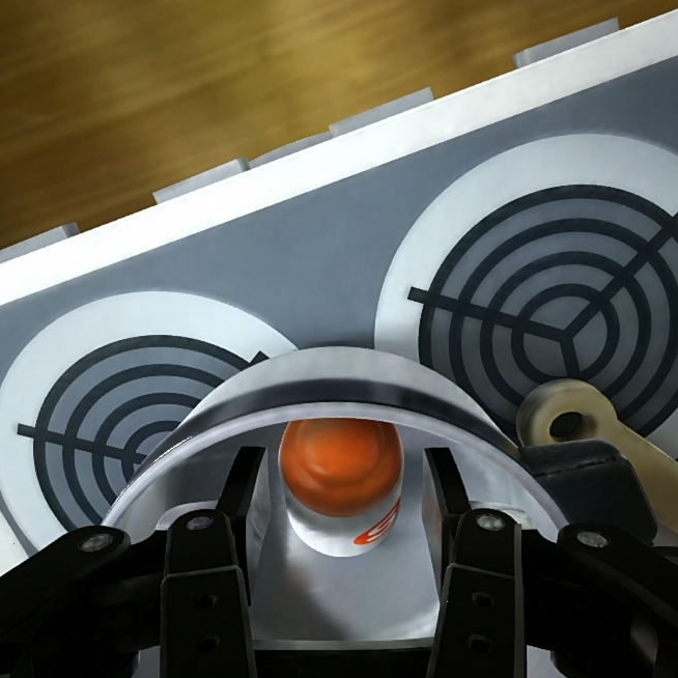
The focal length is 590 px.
Compute the depth of the spot at pixel <335, 400> in camera coordinates. 4.9 in
How far is the spot at pixel <168, 478> from me, looking through this camera? 7.2 in
What's the distance to the spot at pixel <561, 39> from the camera position? 8.1 in
Compute the depth of the spot at pixel <144, 582> in camera coordinates. 4.1 in
How far back from the lens is the spot at pixel <625, 527>? 5.2 in
Can you estimate how far the spot at pixel <625, 527> is from the spot at pixel <78, 530>? 4.6 in
Find the depth of the spot at pixel <78, 530>. 4.3 in
